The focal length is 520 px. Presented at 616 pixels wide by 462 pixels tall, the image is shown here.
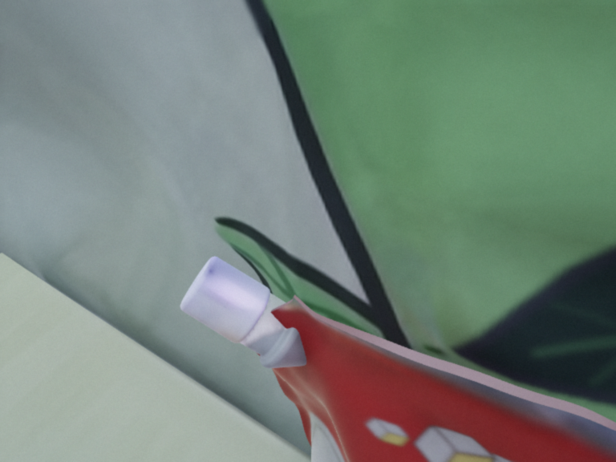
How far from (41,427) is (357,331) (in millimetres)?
317

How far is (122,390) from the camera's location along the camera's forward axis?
14.31 inches

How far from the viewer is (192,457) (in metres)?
0.318

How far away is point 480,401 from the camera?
0.114m

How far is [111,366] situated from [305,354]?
276 mm

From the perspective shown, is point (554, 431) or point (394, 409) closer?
point (554, 431)

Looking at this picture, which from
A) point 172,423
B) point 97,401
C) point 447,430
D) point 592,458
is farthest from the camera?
point 97,401

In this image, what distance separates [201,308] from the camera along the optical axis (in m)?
0.147

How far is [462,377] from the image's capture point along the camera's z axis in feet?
0.363

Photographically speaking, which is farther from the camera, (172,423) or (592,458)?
(172,423)

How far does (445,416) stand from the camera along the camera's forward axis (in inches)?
4.95

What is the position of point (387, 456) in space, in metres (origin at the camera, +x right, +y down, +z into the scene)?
(0.022, 0.063, 0.143)

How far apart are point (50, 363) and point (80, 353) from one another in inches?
0.88

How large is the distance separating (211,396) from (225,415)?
19mm

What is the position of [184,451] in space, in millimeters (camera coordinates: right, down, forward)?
(-77, 138, 322)

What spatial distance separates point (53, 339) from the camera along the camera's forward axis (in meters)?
0.410

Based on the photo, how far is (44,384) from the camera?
377 mm

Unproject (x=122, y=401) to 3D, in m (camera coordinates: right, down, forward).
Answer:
(-0.128, 0.118, 0.356)

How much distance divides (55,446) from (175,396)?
0.265 ft

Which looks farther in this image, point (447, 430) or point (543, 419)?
point (447, 430)

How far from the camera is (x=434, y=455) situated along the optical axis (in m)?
0.136

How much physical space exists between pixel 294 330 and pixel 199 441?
0.213 metres

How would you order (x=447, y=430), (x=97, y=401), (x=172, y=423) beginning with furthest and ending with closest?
(x=97, y=401)
(x=172, y=423)
(x=447, y=430)
